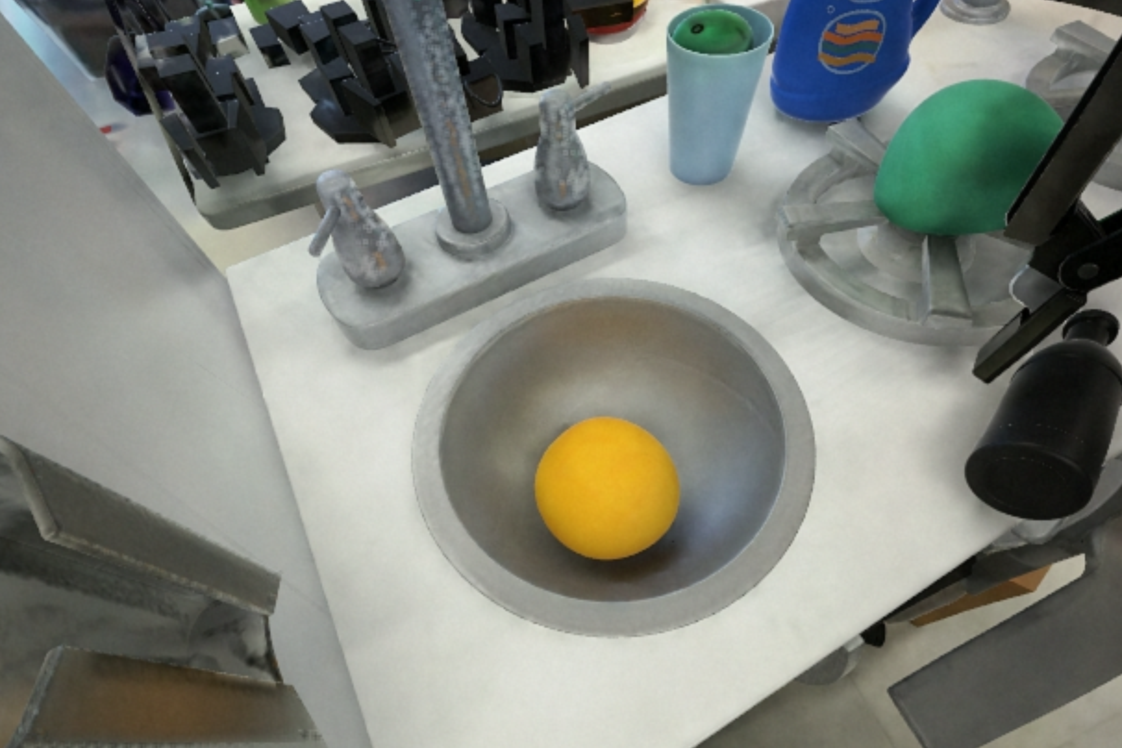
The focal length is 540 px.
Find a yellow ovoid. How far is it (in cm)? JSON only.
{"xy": [613, 482], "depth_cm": 21.4}
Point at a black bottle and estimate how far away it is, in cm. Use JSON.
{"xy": [1067, 454], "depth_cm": 16.2}
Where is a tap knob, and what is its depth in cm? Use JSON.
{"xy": [365, 250], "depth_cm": 22.8}
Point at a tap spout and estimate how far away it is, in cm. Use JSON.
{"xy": [424, 17], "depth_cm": 17.8}
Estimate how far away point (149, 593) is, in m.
0.105
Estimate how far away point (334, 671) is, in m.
0.174
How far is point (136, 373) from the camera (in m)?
0.148
